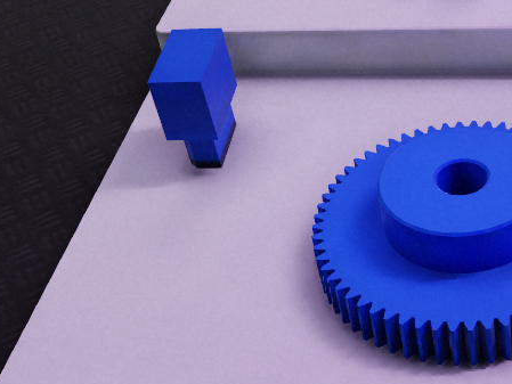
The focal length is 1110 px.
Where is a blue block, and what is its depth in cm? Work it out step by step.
Pixel: (208, 117)
Edges: (192, 28), (192, 163)
Apparent size = 163 - 28 = 135 px
Actual size: about 3.1 cm
Distance = focal length * actual size / apparent size = 1110 * 3.1 / 135 = 25.5 cm
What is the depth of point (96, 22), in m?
0.330
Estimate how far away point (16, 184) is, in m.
0.275
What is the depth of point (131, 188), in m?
0.258
